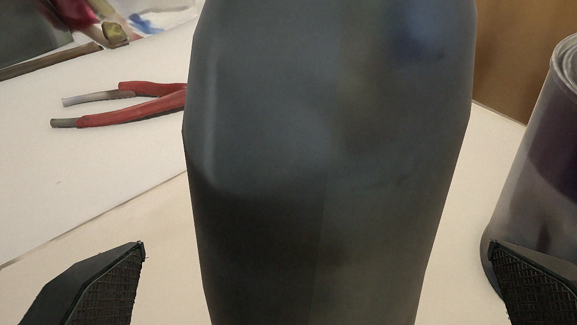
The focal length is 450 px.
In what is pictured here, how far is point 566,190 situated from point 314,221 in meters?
0.16

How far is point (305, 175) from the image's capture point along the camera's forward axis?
8.8cm

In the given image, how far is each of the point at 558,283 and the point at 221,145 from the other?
0.226 feet

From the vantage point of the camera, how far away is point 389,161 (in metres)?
0.09

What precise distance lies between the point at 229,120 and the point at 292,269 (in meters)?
0.04

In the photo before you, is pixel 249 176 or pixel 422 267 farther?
pixel 422 267

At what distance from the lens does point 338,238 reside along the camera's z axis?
9.6 cm

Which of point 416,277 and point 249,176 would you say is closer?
point 249,176

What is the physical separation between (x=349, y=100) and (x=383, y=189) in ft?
0.07

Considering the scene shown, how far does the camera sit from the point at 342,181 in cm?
8.8

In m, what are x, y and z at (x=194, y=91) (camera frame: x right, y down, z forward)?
(-0.021, -0.016, 0.100)

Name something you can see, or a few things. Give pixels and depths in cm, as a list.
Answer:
- red handled pliers (171, 93): 44.2 cm
- long thin rod (37, 62): 49.5 cm

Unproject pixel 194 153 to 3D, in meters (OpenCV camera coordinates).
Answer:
(-0.021, -0.002, 0.102)

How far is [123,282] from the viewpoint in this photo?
98 millimetres

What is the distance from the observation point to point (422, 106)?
8.6 cm

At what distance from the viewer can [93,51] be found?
0.52 m

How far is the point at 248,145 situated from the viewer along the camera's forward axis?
90 mm

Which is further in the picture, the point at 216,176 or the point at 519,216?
the point at 519,216
